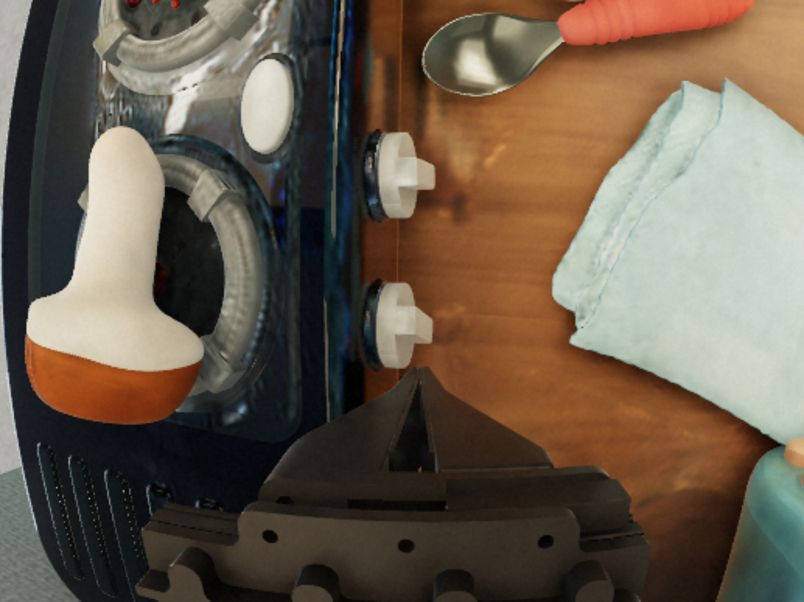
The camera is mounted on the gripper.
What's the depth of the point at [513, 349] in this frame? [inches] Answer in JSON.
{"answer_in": 7.2}
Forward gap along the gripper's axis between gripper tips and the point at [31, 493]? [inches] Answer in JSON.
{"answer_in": 0.3}
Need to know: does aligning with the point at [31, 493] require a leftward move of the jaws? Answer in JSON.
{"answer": true}
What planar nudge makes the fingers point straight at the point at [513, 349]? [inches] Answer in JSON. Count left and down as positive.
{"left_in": -1.3, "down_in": -0.3}
